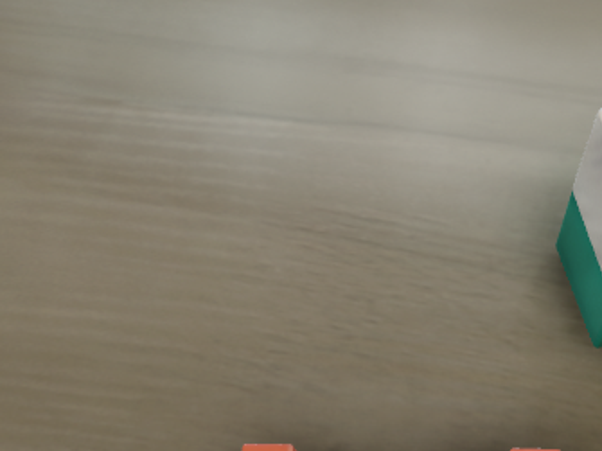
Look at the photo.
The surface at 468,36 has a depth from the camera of 27.6 cm.
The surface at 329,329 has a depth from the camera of 22.9 cm.
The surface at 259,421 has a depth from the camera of 21.9 cm.
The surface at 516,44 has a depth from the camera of 27.3 cm.
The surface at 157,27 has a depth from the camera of 28.4 cm.
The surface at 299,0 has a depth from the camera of 28.7 cm.
